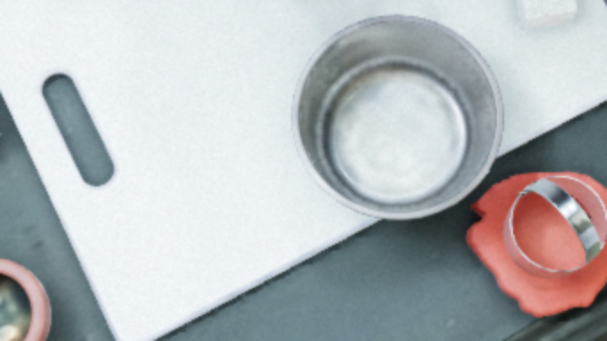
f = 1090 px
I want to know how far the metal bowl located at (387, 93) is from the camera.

67.1 centimetres

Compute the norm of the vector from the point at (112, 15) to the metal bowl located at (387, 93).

18.2 centimetres

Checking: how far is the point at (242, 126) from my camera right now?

67.4 centimetres

